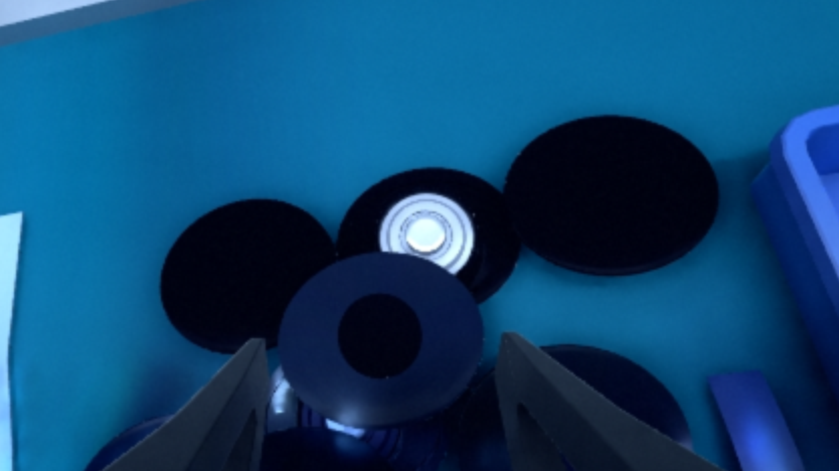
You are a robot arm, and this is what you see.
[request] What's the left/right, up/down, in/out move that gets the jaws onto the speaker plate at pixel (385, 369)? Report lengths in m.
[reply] 0.006 m right, 0.059 m down and 0.052 m forward in the gripper frame.
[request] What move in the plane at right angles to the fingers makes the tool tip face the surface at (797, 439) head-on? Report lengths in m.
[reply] It needs 0.153 m right and 0.072 m down.
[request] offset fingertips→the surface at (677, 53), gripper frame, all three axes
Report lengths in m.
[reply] Go 0.143 m right, 0.040 m up and 0.151 m forward.
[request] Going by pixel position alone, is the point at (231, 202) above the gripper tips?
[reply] Yes.
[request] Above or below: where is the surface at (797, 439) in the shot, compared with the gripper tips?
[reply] In the shot, the surface at (797, 439) is below the gripper tips.
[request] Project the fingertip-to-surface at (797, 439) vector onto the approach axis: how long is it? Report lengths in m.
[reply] Still 0.031 m.
